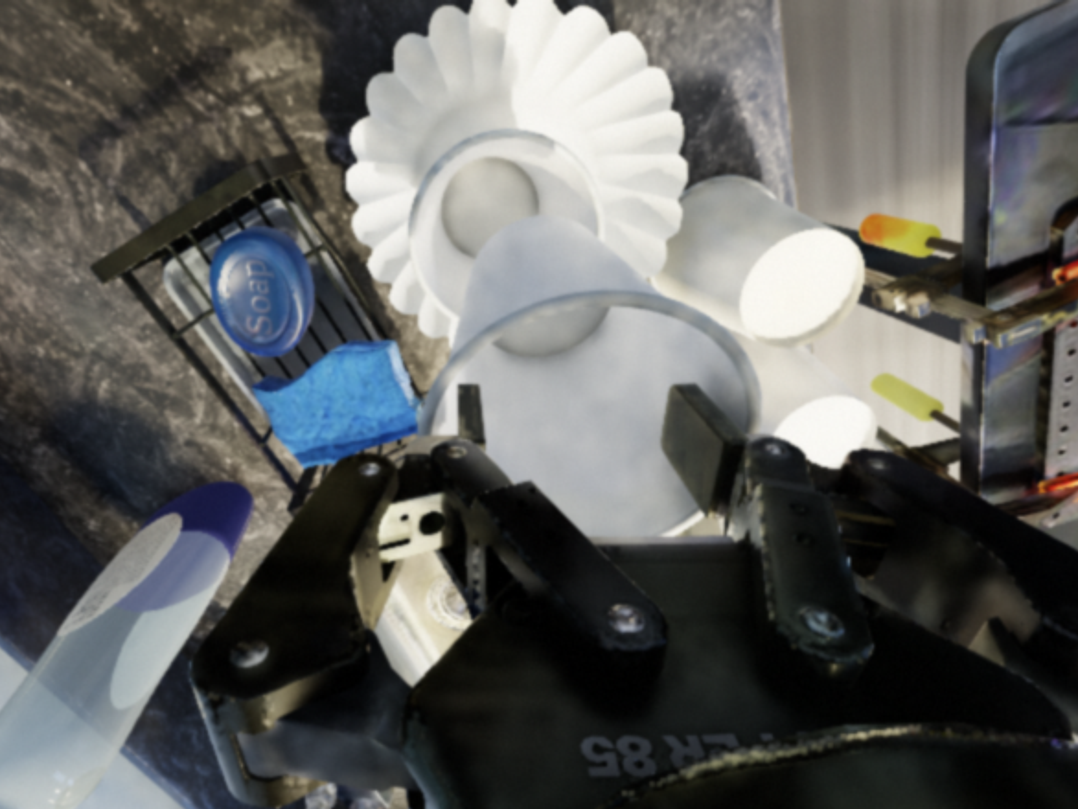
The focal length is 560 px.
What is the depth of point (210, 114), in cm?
33.6
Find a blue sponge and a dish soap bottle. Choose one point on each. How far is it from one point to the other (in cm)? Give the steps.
Blue sponge: at (355, 405), depth ≈ 35.2 cm
Dish soap bottle: at (155, 567), depth ≈ 36.6 cm
Gap across the image ≈ 16.8 cm
Depth gap = 36.6 − 35.2 = 1.4 cm
Straight-line distance = √(gap across the image² + depth gap²) = √(16.8² + 1.4²) = 16.9 cm
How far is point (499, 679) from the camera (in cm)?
7.4
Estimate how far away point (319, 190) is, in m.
0.357
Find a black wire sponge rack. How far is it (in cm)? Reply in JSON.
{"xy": [251, 177], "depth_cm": 26.9}
